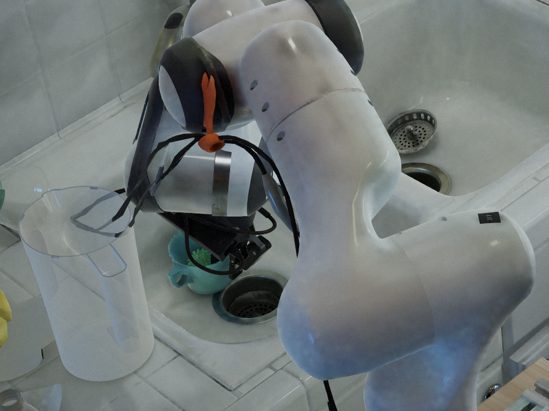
Could you estimate how far the sink strainer at (416, 137) is from the camera?
(A) 2.71 metres
(B) 6.43 metres
(C) 9.91 metres
(D) 4.17 metres
A
Of the two, point (300, 354) and the translucent plastic pitcher at (80, 225), which one is farther back?
(A) the translucent plastic pitcher at (80, 225)
(B) point (300, 354)
A
Point (193, 174) or point (298, 317), farther from camera?
(A) point (298, 317)
(B) point (193, 174)
B
